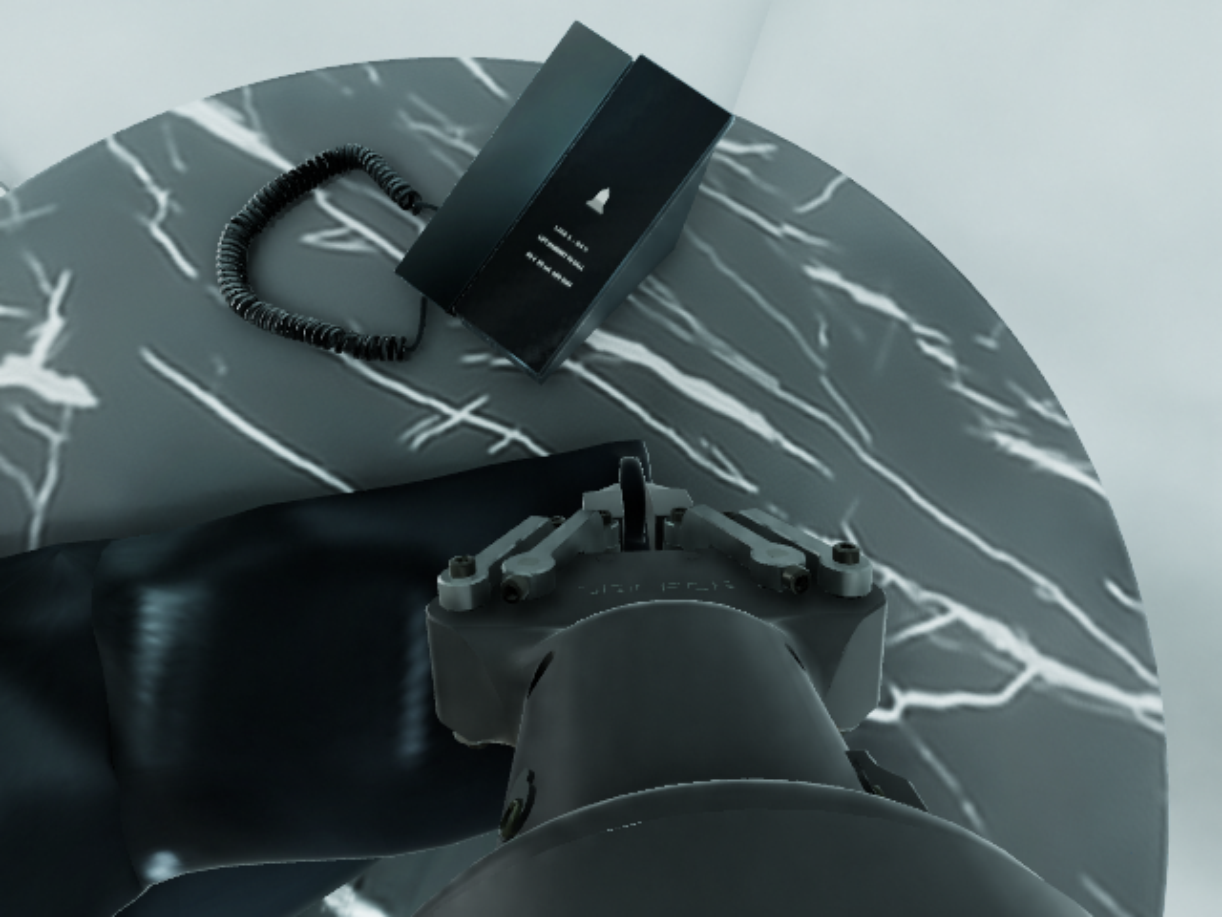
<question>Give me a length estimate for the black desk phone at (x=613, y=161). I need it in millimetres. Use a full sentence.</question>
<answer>The estimated length of the black desk phone at (x=613, y=161) is 195 mm.</answer>
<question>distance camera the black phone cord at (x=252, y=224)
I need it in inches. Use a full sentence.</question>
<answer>Seen from the camera, the black phone cord at (x=252, y=224) lies at a depth of 15.3 in.</answer>
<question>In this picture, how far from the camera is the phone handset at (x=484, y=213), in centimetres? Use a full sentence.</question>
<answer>From the lens, the phone handset at (x=484, y=213) is about 36.7 cm away.</answer>
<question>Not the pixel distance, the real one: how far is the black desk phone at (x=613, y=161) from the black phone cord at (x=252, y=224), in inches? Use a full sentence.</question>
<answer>Going straight from the black desk phone at (x=613, y=161) to the black phone cord at (x=252, y=224) covers 9.4 in.</answer>
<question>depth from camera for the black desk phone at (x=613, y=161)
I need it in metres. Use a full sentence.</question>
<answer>Measured from the camera, the black desk phone at (x=613, y=161) is 0.359 m away.</answer>
